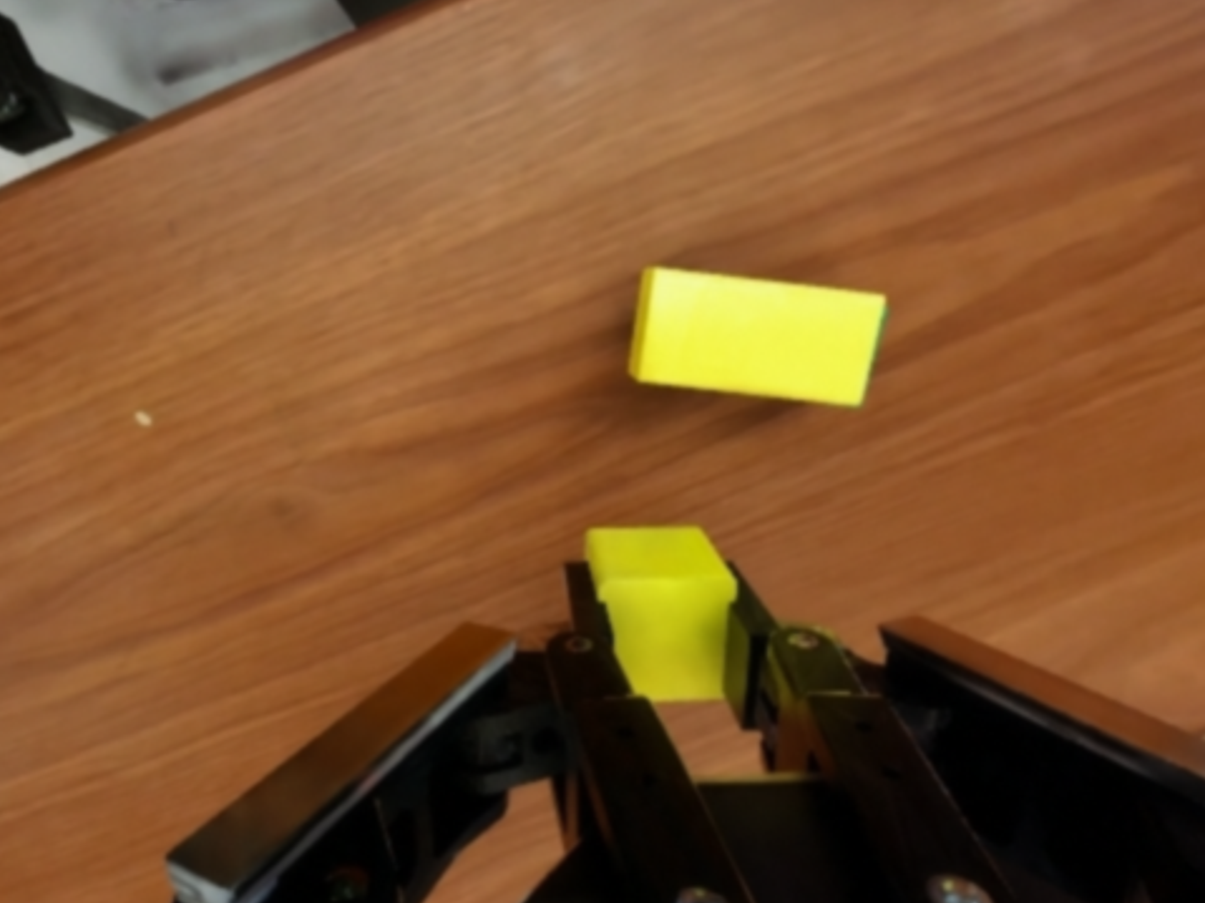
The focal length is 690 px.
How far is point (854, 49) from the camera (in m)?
0.202
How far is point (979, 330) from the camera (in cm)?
22.5
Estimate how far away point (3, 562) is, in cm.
23.1
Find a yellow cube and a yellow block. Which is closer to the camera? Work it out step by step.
Yellow cube: pixel (660, 662), depth ≈ 14.7 cm
Yellow block: pixel (683, 323), depth ≈ 17.5 cm
Depths: 14.7 < 17.5
Closer to the camera: yellow cube
